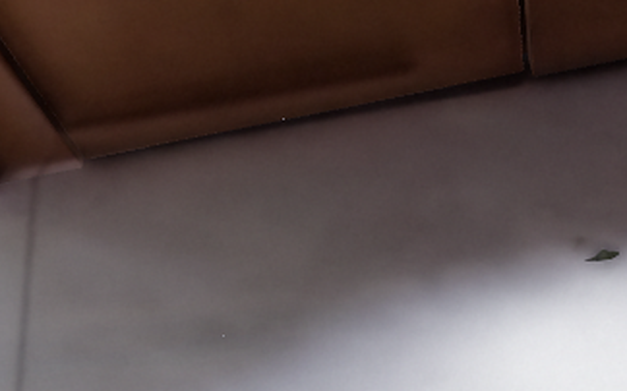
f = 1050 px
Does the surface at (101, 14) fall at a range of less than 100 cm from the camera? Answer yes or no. Yes
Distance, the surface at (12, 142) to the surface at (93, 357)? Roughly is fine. About 17 cm
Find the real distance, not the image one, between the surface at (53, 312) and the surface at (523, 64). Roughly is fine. About 38 cm
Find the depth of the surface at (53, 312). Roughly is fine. About 73 cm
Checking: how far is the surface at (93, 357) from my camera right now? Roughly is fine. About 71 cm
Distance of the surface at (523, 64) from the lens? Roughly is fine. About 76 cm
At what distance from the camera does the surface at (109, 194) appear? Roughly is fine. About 77 cm
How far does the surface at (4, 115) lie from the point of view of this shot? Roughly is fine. About 72 cm
